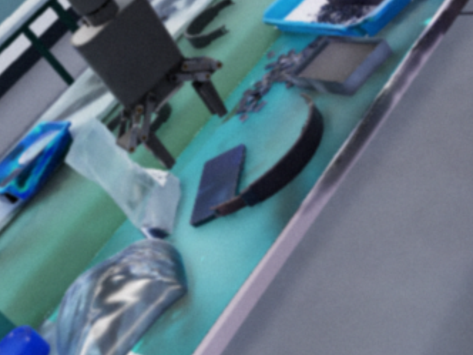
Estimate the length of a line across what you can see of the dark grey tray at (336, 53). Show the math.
Actual size ≈ 11.4 cm
Opposite edges: (314, 91), (368, 37)
Size in the image = √((368 − 314)² + (91 − 37)²) = 76 px
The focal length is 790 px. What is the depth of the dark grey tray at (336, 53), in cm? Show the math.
Depth = focal length × actual size / size in the image = 790 × 11.4 / 76 = 118.5 cm
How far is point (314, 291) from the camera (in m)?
2.183
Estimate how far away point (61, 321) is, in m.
1.096
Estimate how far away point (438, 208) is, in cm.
212.2
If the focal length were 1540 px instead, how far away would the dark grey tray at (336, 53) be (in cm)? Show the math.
Depth = focal length × actual size / size in the image = 1540 × 11.4 / 76 = 231.0 cm
